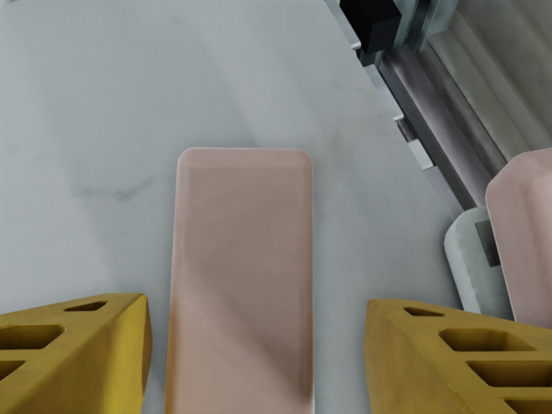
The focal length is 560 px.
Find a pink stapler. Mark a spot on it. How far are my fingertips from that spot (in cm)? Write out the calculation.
Where the fingertips would meet: at (258, 320), depth ≈ 10.2 cm
Pink stapler: at (258, 206), depth ≈ 9.9 cm
Forward = object depth - fingertip depth = 9.9 - 10.2 = -0.3 cm
Right of the fingertips ≈ 0.0 cm
Down from the fingertips ≈ -2.1 cm
Straight-line distance = √(forward² + right² + down²) = √((-0.3)² + 0.0² + (-2.1)²) = 2.1 cm
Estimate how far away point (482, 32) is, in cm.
20.9
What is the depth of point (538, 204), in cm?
9.5
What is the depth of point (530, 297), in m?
0.10
